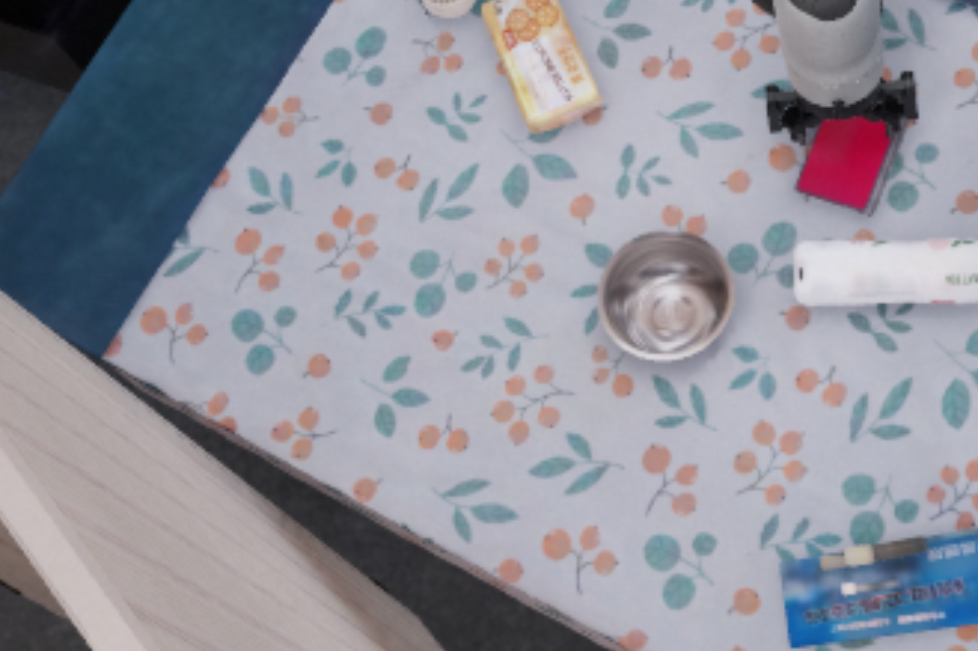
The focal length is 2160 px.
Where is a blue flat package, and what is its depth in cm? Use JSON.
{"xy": [934, 581], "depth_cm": 195.3}
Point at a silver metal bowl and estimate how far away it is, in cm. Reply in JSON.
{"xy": [658, 316], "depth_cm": 208.5}
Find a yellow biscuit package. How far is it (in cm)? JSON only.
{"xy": [566, 87], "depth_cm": 215.6}
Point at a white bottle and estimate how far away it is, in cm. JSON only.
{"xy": [830, 263], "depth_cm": 200.7}
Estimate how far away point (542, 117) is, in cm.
215.3
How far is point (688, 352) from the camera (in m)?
2.015
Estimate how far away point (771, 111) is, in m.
2.001
